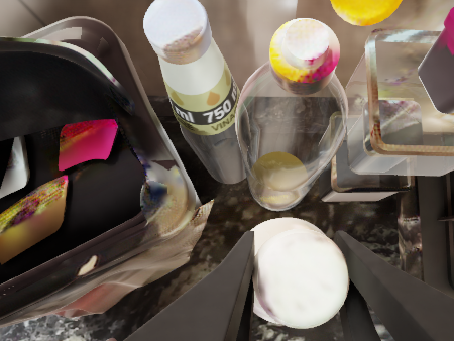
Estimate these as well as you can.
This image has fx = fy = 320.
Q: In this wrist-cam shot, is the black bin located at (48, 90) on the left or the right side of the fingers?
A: left
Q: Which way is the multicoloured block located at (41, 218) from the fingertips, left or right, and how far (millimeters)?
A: left 195
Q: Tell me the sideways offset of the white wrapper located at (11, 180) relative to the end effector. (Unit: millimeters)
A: left 223
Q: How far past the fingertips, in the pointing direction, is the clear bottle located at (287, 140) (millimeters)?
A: 71
